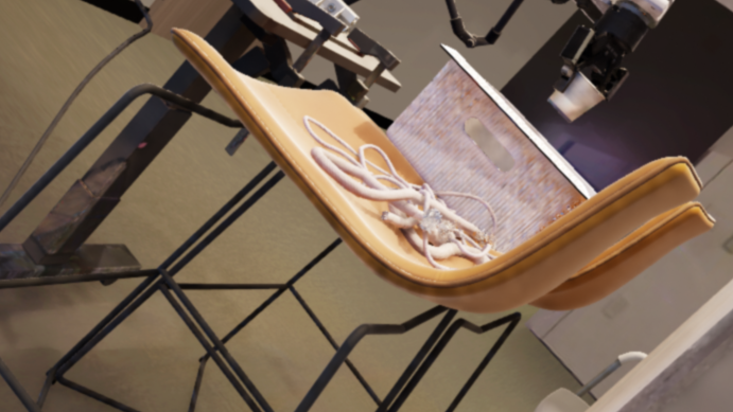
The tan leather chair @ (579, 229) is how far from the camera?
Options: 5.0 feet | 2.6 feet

2.6 feet

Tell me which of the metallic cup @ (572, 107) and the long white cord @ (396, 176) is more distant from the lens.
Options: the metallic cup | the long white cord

the metallic cup

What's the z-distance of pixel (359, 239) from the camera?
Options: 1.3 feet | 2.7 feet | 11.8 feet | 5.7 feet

2.7 feet

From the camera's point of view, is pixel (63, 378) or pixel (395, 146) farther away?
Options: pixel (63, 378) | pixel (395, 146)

pixel (63, 378)

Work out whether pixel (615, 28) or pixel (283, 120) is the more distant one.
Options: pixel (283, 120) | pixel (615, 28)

pixel (615, 28)

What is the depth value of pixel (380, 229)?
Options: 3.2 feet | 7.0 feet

3.2 feet

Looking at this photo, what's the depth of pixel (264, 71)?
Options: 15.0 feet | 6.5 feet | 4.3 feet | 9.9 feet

4.3 feet

